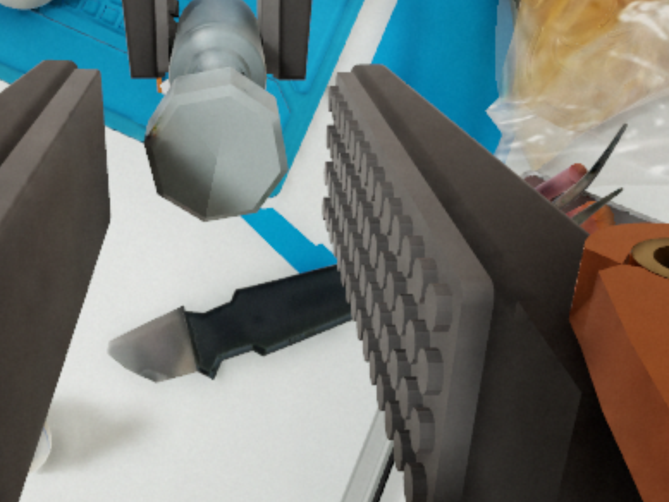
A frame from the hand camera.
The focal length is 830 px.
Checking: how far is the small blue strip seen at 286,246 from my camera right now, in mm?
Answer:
About 316 mm
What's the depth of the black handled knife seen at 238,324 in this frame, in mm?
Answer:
About 306 mm
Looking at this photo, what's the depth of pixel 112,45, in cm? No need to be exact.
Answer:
About 32 cm
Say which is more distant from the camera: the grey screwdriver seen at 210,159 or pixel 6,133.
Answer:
The grey screwdriver seen at 210,159
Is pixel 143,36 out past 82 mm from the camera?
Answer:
Yes
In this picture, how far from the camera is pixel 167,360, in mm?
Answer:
About 304 mm
